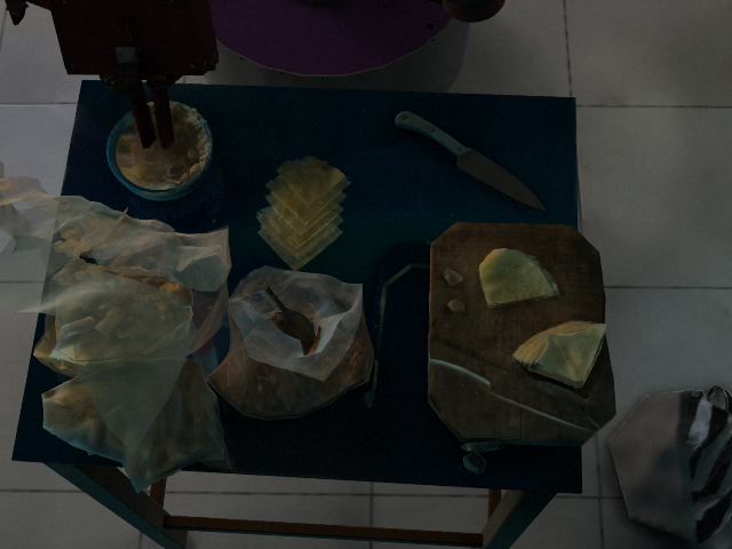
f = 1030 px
nearer the camera? the wooden cutting board @ [484, 392] or the fanned pale yellow sheets @ [308, 178] -> The wooden cutting board.
Tell me the distance from the viewpoint to the surface at [525, 422]. (Unit: centimetres) Round it. Don't use digits. -> One hundred three centimetres.
I'm wondering how far the wooden cutting board @ [484, 392] is from the fanned pale yellow sheets @ [308, 178]. (Unit: centimetres) Round it. Don't use digits. -> Thirty-four centimetres.
What's the depth of the surface at [638, 44] in this frame (centimetres)? Round it. Don't use digits. -> Two hundred seventeen centimetres.
What's the camera's distance to the surface at [57, 2] (centimetres)? Round it. Don't use digits. -> One hundred six centimetres.
What is the distance between the camera and the surface at [525, 63] (centimetres)? Round it. Don't use digits. -> Two hundred fifteen centimetres.
